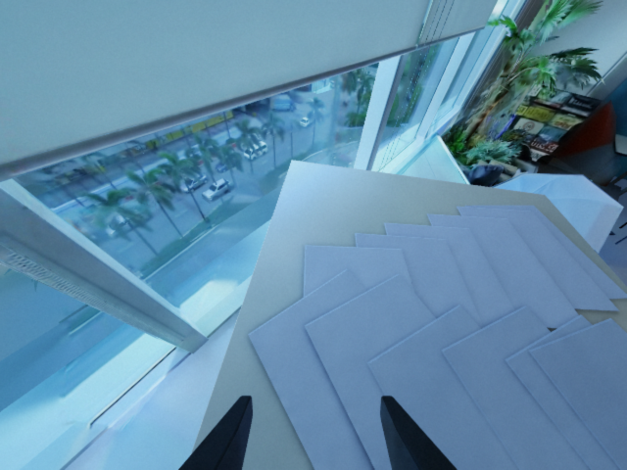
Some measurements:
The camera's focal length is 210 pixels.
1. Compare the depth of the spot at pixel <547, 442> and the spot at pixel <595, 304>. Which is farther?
The spot at pixel <595, 304>.
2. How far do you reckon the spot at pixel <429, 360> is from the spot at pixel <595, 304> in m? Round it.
0.39 meters.
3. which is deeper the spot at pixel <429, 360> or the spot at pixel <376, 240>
The spot at pixel <376, 240>.
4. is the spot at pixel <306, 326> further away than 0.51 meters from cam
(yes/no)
No.
